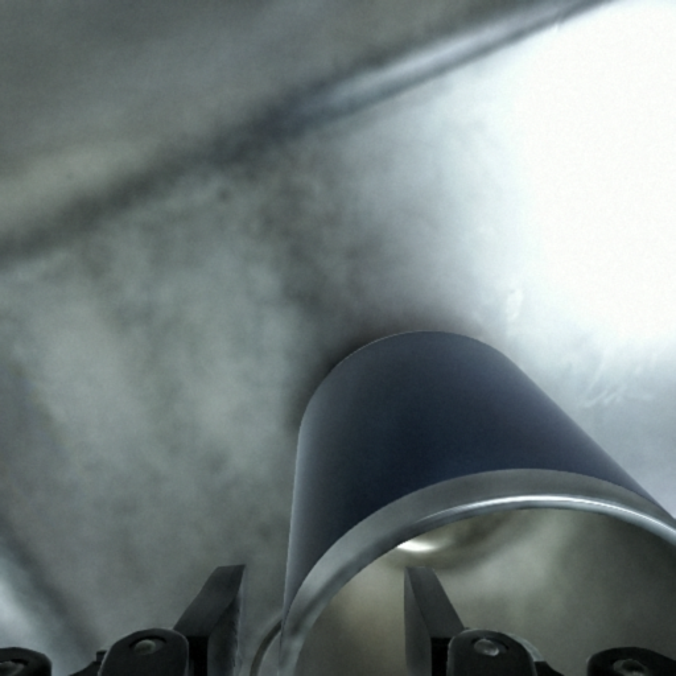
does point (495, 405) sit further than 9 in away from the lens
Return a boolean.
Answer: false
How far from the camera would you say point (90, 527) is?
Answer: That's 19.7 cm.
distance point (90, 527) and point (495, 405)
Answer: Somewhere around 16.9 cm.
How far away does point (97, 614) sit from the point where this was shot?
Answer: Estimated at 20.8 cm.
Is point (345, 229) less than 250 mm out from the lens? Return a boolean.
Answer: true
